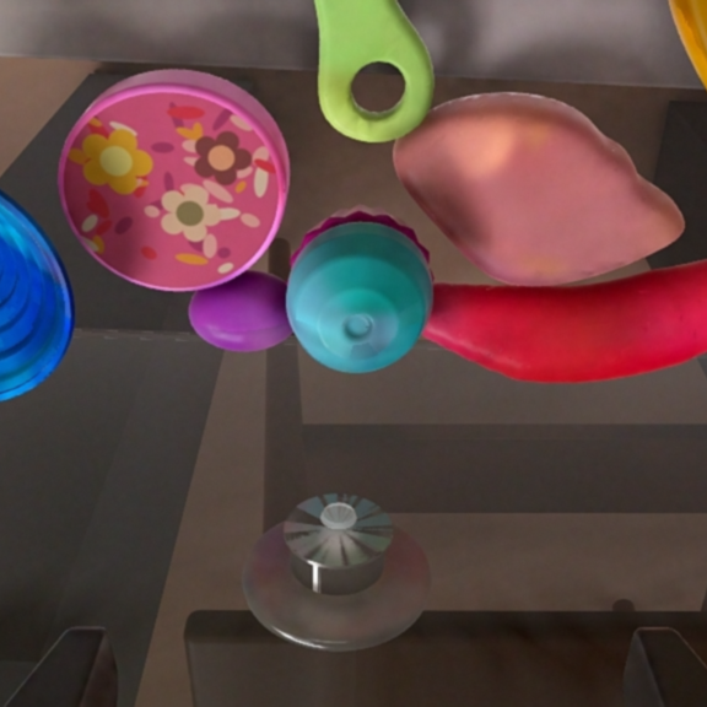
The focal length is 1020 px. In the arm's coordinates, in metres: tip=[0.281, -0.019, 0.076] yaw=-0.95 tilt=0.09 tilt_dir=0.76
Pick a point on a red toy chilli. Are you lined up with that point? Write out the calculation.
Red toy chilli: at (581, 320)
Where the gripper would land: (374, 188)
Error right in the picture ≈ 0.045 m
Error up in the picture ≈ -0.023 m
Picture right, in the arm's axes = (cos(yaw), sin(yaw)) = (cos(-0.95), sin(-0.95)) = (0.582, -0.813)
Picture up, in the arm's axes = (-sin(yaw), cos(yaw)) = (0.813, 0.582)
Move = error right × picture right + error up × picture up = 0.045 × (0.582, -0.813) + (-0.023) × (0.813, 0.582) = (0.007, -0.050) m
New position = tip + move = (0.281, -0.019) + (0.007, -0.050) = (0.288, -0.069) m
Length of the move = √(0.007² + (-0.050)²) = 0.050 m
Lined up (within 0.02 m)? 0.050 ≥ 0.02, so no
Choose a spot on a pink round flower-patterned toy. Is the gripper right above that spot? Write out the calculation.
Pink round flower-patterned toy: at (193, 212)
Where the gripper would land: (374, 188)
Error right in the picture ≈ -0.039 m
Error up in the picture ≈ 0.001 m
Picture right, in the arm's axes = (cos(yaw), sin(yaw)) = (cos(-0.95), sin(-0.95)) = (0.582, -0.813)
Picture up, in the arm's axes = (-sin(yaw), cos(yaw)) = (0.813, 0.582)
Move = error right × picture right + error up × picture up = -0.039 × (0.582, -0.813) + 0.001 × (0.813, 0.582) = (-0.022, 0.032) m
New position = tip + move = (0.281, -0.019) + (-0.022, 0.032) = (0.259, 0.013) m
Length of the move = √((-0.022)² + 0.032²) = 0.039 m
Lined up (within 0.02 m)? 0.039 ≥ 0.02, so no
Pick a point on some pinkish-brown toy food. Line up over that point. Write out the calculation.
Pinkish-brown toy food: at (501, 182)
Where the gripper would land: (374, 188)
Error right in the picture ≈ 0.027 m
Error up in the picture ≈ 0.008 m
Picture right, in the arm's axes = (cos(yaw), sin(yaw)) = (cos(-0.95), sin(-0.95)) = (0.582, -0.813)
Picture up, in the arm's axes = (-sin(yaw), cos(yaw)) = (0.813, 0.582)
Move = error right × picture right + error up × picture up = 0.027 × (0.582, -0.813) + 0.008 × (0.813, 0.582) = (0.022, -0.017) m
New position = tip + move = (0.281, -0.019) + (0.022, -0.017) = (0.303, -0.036) m
Length of the move = √(0.022² + (-0.017)²) = 0.028 m
Already lined up (within 0.02 m)? 0.028 ≥ 0.02, so no
